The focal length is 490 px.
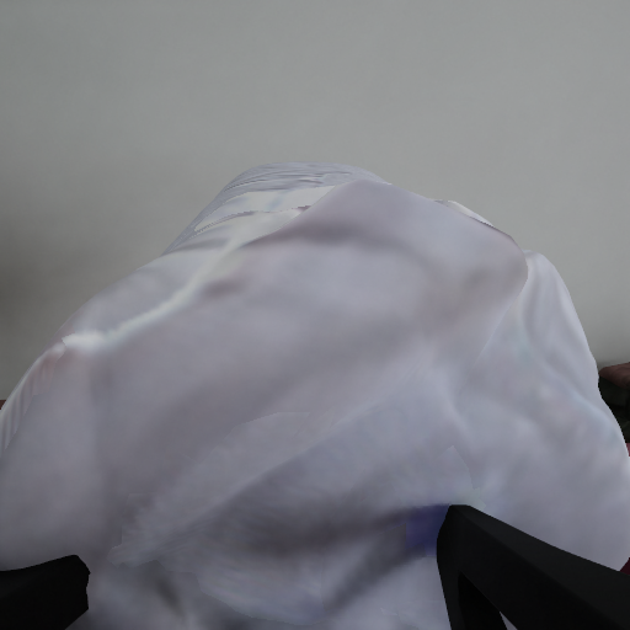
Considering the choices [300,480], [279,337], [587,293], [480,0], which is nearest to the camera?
[279,337]

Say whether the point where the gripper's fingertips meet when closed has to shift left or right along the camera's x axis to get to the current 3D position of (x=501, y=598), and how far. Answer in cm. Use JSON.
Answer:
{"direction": "right", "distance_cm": 3.0}

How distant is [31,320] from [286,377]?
2.248ft

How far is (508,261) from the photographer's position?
71 millimetres

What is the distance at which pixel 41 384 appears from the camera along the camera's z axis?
59 mm

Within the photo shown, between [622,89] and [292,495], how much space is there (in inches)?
28.34

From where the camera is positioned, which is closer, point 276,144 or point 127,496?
point 127,496

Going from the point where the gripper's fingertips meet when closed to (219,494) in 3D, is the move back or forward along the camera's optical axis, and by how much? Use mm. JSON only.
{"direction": "back", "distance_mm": 27}

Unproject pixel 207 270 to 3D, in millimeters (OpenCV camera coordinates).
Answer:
(-15, -6, 68)

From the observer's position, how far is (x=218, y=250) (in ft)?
0.23

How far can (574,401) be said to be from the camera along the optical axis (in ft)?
0.29

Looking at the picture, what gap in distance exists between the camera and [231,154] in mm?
601

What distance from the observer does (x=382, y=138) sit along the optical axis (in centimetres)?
60.7

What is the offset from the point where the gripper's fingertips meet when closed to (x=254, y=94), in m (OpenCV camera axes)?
(-0.067, -0.306, 0.483)

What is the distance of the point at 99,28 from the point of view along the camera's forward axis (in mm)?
555

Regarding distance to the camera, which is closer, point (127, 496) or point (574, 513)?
point (127, 496)

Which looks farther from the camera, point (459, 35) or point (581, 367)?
point (459, 35)

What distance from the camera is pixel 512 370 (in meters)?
0.08

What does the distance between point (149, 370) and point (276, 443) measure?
0.79 inches

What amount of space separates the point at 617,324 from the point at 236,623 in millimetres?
739

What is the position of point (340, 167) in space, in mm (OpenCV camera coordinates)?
(16, -92, 308)

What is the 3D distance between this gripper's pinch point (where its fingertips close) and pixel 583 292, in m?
0.69

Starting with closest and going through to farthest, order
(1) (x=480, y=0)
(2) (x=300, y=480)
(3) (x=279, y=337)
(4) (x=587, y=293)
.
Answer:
(3) (x=279, y=337)
(2) (x=300, y=480)
(1) (x=480, y=0)
(4) (x=587, y=293)

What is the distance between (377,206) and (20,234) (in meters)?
0.67

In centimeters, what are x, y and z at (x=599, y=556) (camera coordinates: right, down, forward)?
(5.5, 4.6, 9.5)

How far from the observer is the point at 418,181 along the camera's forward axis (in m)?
0.62

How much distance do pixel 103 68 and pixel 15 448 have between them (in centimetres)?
62.3
